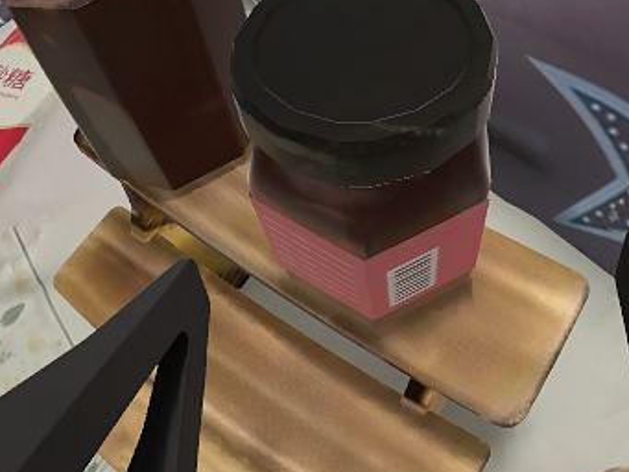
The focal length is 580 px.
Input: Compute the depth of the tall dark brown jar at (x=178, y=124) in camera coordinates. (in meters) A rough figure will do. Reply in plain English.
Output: The tall dark brown jar at (x=178, y=124) has a depth from the camera of 0.18 m.
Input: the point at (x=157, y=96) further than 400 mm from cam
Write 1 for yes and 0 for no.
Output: 0
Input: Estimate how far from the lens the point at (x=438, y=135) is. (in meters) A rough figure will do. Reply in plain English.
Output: From the viewpoint of this photo, the point at (x=438, y=135) is 0.10 m away.
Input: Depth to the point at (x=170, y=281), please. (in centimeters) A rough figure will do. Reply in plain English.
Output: Relative to the camera, the point at (x=170, y=281) sits at a depth of 10 cm.
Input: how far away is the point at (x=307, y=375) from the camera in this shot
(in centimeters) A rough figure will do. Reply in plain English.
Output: The estimated depth of the point at (x=307, y=375) from the camera is 22 cm.
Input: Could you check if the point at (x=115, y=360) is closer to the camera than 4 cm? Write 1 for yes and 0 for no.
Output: 0
